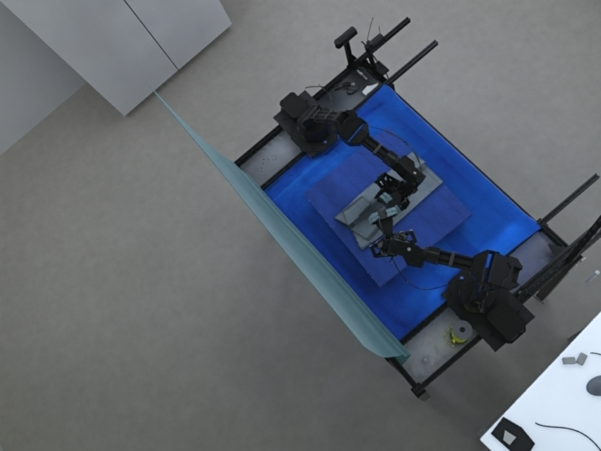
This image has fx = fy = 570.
pixel (401,80) camera distance ... 3.22m
the black angular block at (517,443) camera distance ... 1.89m
the spool at (463,333) camera distance ... 1.94m
pixel (299,273) camera distance ... 3.01m
pixel (527,158) camera distance ... 2.91m
pixel (415,52) camera distance ... 3.25m
direct distance the spool at (463,333)–the black angular block at (517,443) ... 0.40m
estimated depth of pixel (207,373) ... 2.96m
